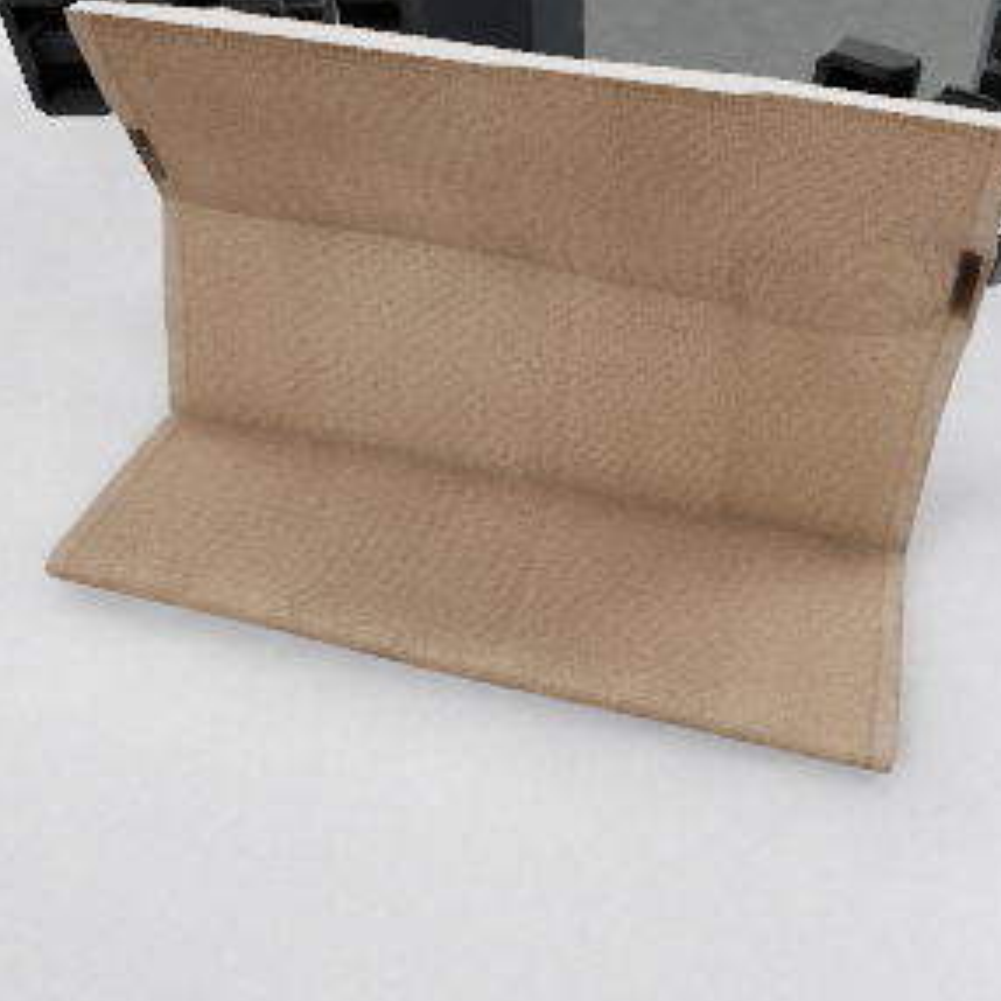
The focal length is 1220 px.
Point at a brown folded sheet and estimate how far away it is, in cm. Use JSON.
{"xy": [523, 299], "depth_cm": 50.0}
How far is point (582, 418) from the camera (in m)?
0.514
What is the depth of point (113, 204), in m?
0.693
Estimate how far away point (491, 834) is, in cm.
42.2
